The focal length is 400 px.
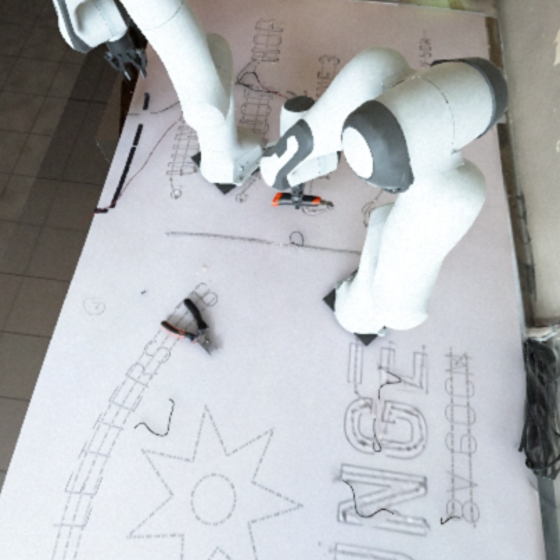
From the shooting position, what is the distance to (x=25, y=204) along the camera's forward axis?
2.23 m

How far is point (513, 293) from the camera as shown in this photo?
113.6 cm

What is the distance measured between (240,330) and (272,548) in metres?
0.50

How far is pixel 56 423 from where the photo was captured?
1016 millimetres

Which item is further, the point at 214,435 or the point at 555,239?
the point at 555,239

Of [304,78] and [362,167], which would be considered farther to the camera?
[304,78]

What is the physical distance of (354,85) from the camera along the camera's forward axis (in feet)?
1.74

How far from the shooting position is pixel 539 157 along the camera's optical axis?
3.827 ft

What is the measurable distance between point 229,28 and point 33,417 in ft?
4.71

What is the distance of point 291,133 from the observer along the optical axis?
2.282 ft

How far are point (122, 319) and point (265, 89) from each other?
881 mm

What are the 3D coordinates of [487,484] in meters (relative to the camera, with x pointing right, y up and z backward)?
(0.490, -0.480, -0.975)

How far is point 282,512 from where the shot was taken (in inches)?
37.02

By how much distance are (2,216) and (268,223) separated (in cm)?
184.4

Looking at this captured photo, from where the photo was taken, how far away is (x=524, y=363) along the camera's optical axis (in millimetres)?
1064

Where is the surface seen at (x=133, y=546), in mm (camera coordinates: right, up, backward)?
(-327, -591, -912)

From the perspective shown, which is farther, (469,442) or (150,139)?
(150,139)
